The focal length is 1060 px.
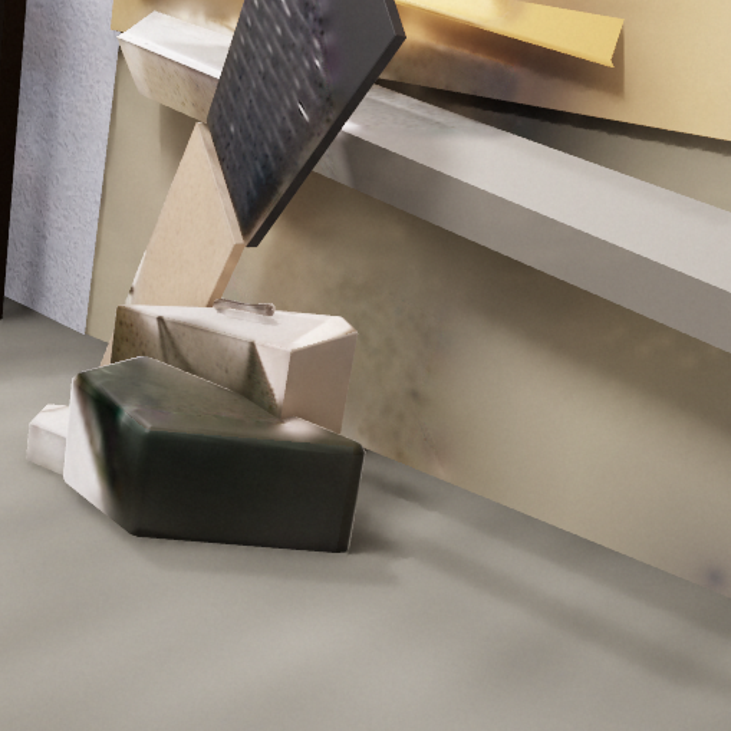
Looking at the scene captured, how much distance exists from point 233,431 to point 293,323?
148 millimetres

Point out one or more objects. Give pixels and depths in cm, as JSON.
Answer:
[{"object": "dark angular block", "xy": [249, 491], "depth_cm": 98.5}]

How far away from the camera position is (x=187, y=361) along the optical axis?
110.7 cm

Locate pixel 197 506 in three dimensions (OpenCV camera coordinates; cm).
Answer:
(-15.5, 12.9, 98.2)

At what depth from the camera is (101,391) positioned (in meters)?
1.01

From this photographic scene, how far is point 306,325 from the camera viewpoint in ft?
3.50

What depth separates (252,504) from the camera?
989 mm

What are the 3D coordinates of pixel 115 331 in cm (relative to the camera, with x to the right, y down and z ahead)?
(-28.1, -3.9, 119.5)

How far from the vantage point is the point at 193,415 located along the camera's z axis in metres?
0.99

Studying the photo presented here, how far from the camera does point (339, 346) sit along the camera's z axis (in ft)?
3.46

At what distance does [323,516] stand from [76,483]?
250 mm

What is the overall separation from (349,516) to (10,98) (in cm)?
83.3

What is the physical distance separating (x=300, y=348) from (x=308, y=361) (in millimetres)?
19

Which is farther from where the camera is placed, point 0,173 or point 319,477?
point 0,173

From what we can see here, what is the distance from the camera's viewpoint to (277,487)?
98.8cm

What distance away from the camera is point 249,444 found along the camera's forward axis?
0.97 m

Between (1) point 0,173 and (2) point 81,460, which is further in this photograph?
(1) point 0,173

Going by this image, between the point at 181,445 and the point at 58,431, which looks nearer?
the point at 181,445
